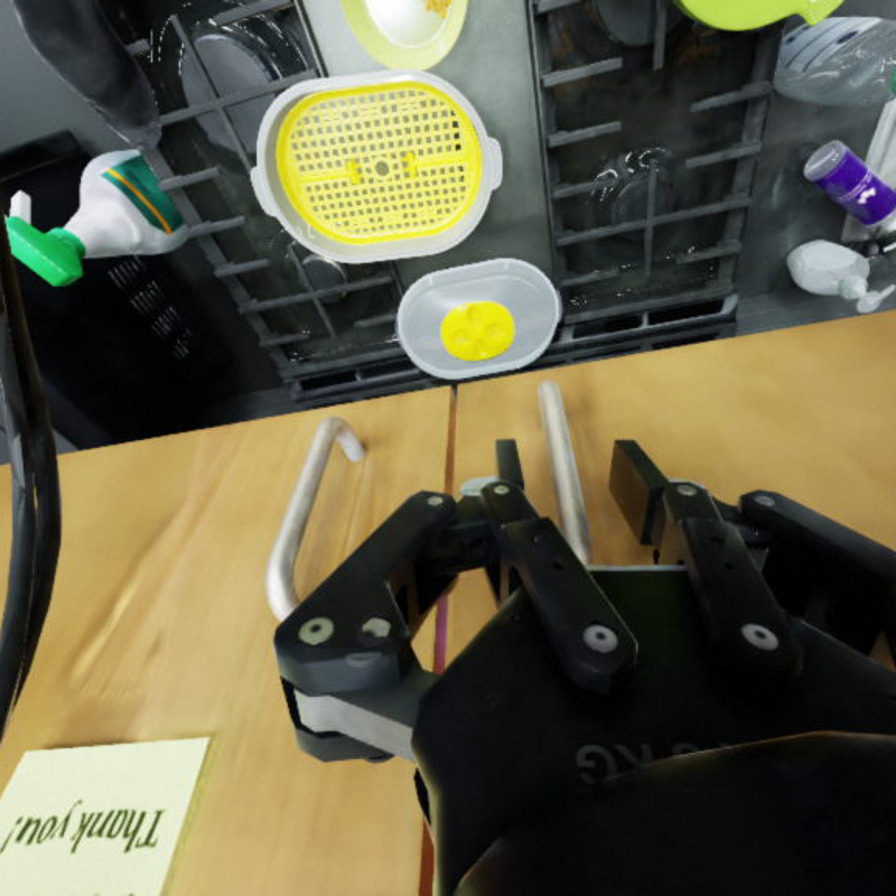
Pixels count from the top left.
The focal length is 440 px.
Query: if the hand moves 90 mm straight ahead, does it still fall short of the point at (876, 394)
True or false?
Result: false
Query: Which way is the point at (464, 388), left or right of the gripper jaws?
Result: left
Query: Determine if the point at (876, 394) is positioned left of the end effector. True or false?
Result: false
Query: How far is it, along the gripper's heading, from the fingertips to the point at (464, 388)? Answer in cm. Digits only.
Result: 10.3
